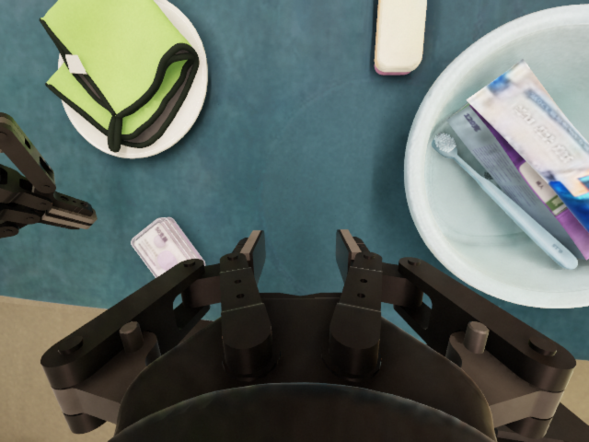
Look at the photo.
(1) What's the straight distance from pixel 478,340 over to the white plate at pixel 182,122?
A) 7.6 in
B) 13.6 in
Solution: B
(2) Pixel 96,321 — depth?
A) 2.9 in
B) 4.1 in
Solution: A
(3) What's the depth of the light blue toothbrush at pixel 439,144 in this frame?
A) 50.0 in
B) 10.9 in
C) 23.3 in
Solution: B
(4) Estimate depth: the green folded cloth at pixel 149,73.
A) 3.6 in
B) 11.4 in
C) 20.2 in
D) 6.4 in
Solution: B
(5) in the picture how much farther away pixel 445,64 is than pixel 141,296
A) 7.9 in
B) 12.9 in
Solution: A
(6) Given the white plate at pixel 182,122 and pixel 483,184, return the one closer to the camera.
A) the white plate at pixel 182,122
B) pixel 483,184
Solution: B
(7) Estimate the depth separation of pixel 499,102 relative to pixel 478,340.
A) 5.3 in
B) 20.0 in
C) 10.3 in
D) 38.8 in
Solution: A
